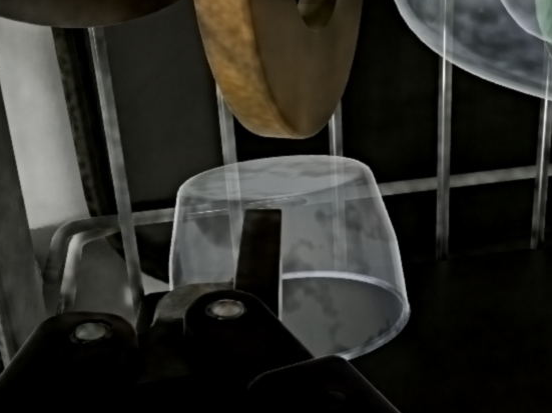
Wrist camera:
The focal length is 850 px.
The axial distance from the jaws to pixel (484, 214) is 13 centimeters.
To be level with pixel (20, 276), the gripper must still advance 2 centimeters.
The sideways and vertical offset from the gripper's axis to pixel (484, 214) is 4 centimeters right and 5 centimeters down.
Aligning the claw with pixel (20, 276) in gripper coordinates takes 9 centimeters left and 2 centimeters down.
